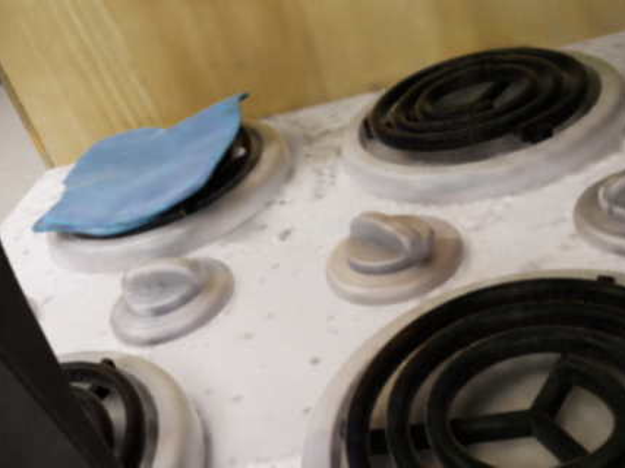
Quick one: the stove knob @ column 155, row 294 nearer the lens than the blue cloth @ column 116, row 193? Yes
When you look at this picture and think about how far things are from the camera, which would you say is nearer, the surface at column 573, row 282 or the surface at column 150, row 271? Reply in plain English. Comparing the surface at column 573, row 282 with the surface at column 150, row 271, the nearer to the camera is the surface at column 573, row 282.
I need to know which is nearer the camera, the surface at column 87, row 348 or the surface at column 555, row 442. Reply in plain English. Between the surface at column 87, row 348 and the surface at column 555, row 442, the one closer to the camera is the surface at column 555, row 442.
